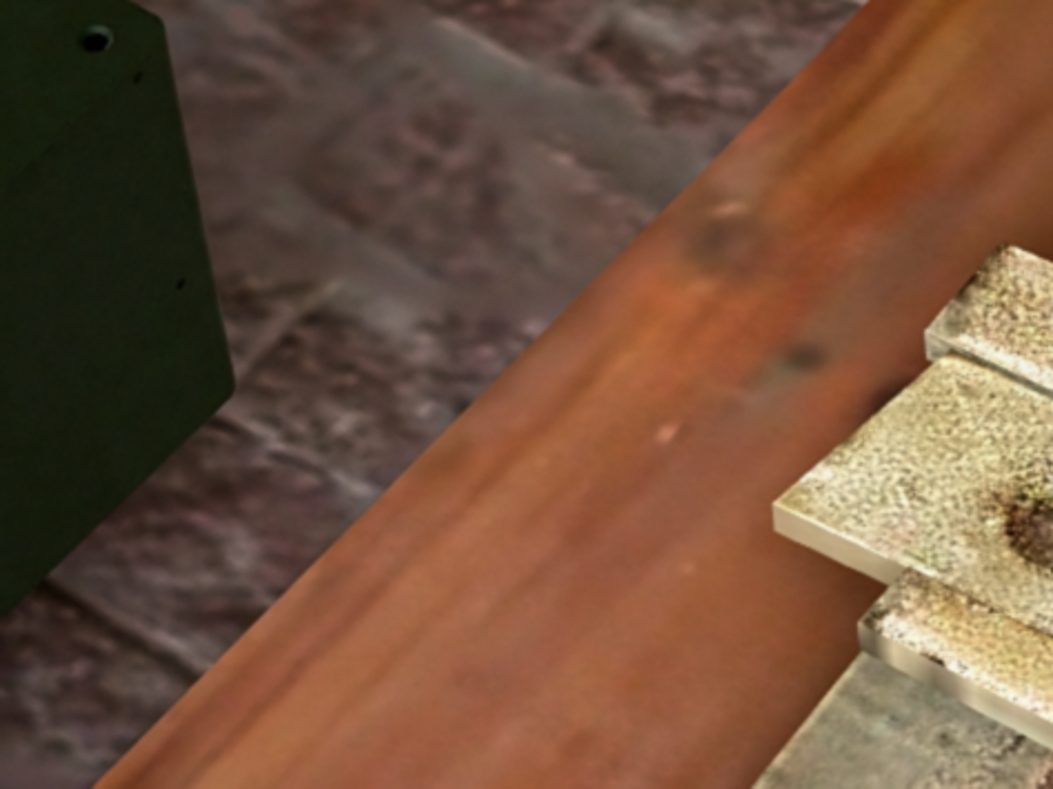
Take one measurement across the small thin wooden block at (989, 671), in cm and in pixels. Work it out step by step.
Real span ≈ 1.8 cm
Edges: (971, 708), (1016, 620)
Span in the image = √((1016 - 971)² + (708 - 620)²) = 99 px
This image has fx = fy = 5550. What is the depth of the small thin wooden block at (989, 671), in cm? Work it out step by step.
Depth = focal length × real span / span in the image = 5550 × 1.8 / 99 = 100.9 cm
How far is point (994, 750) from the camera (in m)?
1.016
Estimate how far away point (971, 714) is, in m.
1.022
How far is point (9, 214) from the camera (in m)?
1.882
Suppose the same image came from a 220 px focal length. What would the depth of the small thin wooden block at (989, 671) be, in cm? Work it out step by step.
Depth = focal length × real span / span in the image = 220 × 1.8 / 99 = 4.0 cm
